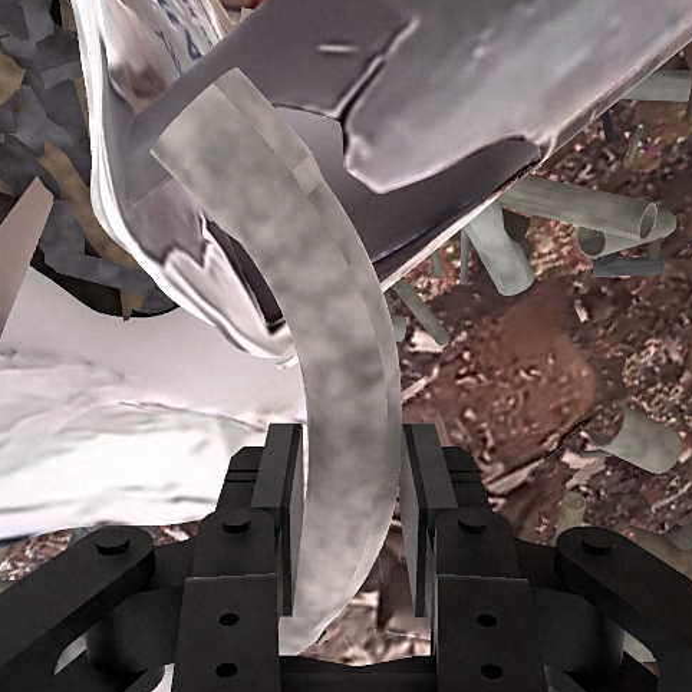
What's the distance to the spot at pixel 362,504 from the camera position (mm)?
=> 175 millimeters.
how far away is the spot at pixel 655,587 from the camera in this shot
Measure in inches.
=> 4.6 inches.
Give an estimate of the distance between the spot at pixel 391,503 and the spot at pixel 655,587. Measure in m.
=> 0.071 meters.
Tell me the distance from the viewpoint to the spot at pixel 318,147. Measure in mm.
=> 386 millimeters.
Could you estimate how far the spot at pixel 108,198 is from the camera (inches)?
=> 10.5 inches.
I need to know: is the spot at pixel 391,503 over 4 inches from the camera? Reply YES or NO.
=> YES.
